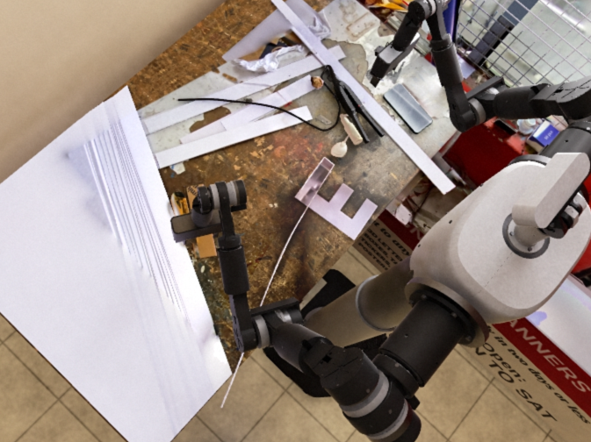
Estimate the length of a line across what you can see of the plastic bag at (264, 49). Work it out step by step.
Real size ≈ 14.0 cm
Opposite edges: (250, 32), (278, 65)
Size in pixels = sqrt((278 - 250)^2 + (65 - 32)^2) = 43 px
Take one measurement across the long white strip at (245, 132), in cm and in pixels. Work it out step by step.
Real size ≈ 43.7 cm
Opposite edges: (157, 161), (294, 116)
Size in pixels = sqrt((294 - 157)^2 + (161 - 116)^2) = 144 px
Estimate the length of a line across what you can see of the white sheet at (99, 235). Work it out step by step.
Real size ≈ 79.7 cm
Opposite edges: (27, 161), (230, 370)
Size in pixels = sqrt((230 - 27)^2 + (370 - 161)^2) = 291 px
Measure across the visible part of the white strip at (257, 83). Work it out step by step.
Real size ≈ 35.9 cm
Opposite edges: (219, 98), (322, 59)
Size in pixels = sqrt((322 - 219)^2 + (98 - 59)^2) = 110 px
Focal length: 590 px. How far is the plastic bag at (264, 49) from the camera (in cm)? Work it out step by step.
Depth = focal length * real size / size in pixels = 590 * 14.0 / 43 = 192.1 cm
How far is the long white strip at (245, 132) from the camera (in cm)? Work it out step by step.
Depth = focal length * real size / size in pixels = 590 * 43.7 / 144 = 179.0 cm
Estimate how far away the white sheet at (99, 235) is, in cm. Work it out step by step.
Depth = focal length * real size / size in pixels = 590 * 79.7 / 291 = 161.6 cm
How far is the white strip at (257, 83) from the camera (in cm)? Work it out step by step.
Depth = focal length * real size / size in pixels = 590 * 35.9 / 110 = 192.6 cm
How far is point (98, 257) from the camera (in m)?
1.568
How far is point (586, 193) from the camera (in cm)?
114.5
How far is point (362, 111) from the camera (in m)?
1.799
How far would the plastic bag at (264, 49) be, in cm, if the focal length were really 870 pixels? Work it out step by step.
Depth = focal length * real size / size in pixels = 870 * 14.0 / 43 = 283.3 cm
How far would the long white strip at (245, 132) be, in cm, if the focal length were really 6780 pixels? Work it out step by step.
Depth = focal length * real size / size in pixels = 6780 * 43.7 / 144 = 2057.5 cm
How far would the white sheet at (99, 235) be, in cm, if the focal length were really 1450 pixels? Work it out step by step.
Depth = focal length * real size / size in pixels = 1450 * 79.7 / 291 = 397.1 cm
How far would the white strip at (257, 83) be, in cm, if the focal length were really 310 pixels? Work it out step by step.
Depth = focal length * real size / size in pixels = 310 * 35.9 / 110 = 101.2 cm
